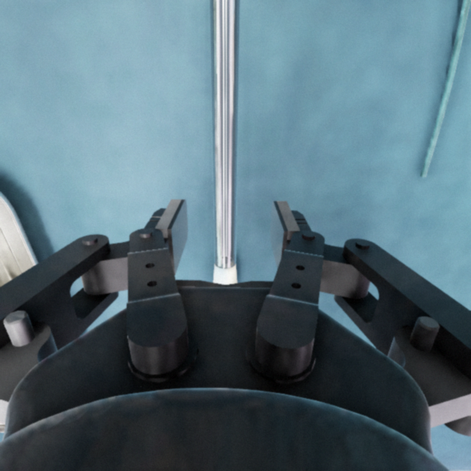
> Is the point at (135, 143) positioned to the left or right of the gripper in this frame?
That's left.
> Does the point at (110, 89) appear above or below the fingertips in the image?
The point at (110, 89) appears above the fingertips in the image.
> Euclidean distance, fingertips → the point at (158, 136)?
7.6cm away.
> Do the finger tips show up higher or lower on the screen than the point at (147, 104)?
The finger tips are lower in the 2D image.
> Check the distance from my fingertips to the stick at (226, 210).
Around 3.8cm, I'd say.
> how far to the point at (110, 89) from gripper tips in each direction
Move the gripper 6.9cm left, 5.9cm up and 5.4cm forward.
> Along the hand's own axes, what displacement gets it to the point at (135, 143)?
The TCP reaches the point at (135, 143) after a tool-frame translation of 5.8cm left, 2.8cm up and 5.4cm forward.
